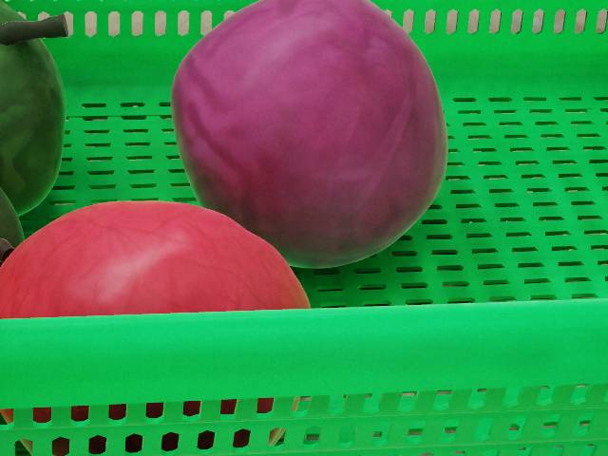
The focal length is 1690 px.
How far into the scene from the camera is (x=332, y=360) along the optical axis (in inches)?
11.95

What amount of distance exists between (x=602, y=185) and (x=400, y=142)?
0.331 ft

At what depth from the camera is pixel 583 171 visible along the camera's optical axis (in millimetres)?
517

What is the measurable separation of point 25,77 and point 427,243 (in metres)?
0.123

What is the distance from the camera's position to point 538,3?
548 millimetres

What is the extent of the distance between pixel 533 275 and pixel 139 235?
15.0 centimetres

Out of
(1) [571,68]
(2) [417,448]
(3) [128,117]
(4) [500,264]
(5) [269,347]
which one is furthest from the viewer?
(1) [571,68]

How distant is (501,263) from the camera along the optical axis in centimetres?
47.8

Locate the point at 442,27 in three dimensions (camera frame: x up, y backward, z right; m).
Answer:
(0.065, -0.546, 0.045)

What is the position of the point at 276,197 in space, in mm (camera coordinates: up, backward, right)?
(8, -431, -7)

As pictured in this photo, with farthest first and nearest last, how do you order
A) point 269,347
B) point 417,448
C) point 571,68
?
point 571,68 > point 417,448 > point 269,347

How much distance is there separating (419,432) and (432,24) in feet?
0.654

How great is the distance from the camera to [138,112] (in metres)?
0.521

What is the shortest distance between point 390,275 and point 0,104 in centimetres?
11.7

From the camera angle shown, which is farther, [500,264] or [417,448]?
[500,264]

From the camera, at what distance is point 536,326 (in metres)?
0.311

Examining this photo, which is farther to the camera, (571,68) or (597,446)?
(571,68)

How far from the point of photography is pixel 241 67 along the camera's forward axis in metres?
0.432

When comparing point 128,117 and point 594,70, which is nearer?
point 128,117

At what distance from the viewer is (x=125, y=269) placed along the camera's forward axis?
356 mm

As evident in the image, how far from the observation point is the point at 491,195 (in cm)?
50.3

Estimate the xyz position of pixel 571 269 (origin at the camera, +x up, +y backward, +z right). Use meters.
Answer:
(-0.012, -0.479, 0.076)

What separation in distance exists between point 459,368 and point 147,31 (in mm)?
250
